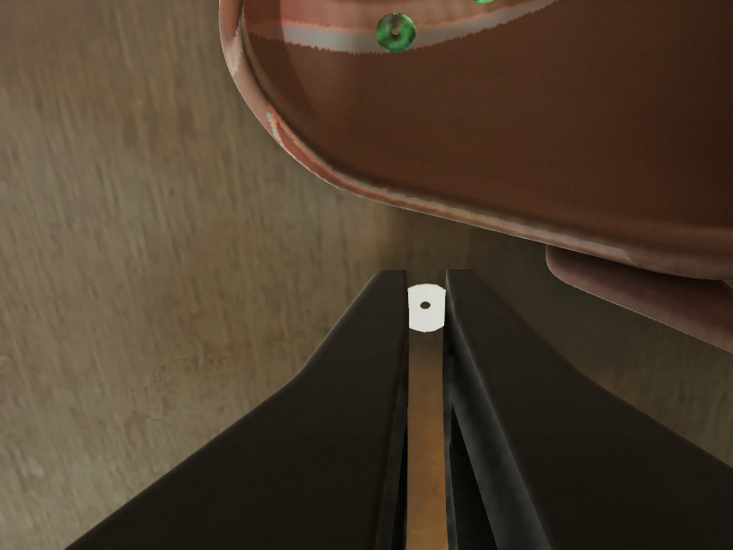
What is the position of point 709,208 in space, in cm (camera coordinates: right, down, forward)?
(5.0, -1.0, 14.9)

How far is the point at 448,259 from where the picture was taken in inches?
7.53

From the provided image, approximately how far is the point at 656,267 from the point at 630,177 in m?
0.021

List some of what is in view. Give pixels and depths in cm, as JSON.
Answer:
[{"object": "green sequin", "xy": [404, 37], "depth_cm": 15.1}]

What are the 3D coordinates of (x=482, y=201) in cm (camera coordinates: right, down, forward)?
(1.7, -1.0, 14.7)

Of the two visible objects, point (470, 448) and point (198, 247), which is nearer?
point (470, 448)

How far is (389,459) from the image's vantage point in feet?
0.199

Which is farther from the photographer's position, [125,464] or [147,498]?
[125,464]

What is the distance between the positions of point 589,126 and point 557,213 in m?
0.019

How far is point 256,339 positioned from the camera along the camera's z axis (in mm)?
204

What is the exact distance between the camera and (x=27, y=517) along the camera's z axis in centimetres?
23.6

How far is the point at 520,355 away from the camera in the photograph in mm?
76

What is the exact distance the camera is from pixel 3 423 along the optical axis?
0.220m

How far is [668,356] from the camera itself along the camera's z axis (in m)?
0.202

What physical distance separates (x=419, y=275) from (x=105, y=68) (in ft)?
0.220

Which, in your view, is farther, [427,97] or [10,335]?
[10,335]

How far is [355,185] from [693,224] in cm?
4.9

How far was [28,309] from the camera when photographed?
202 millimetres
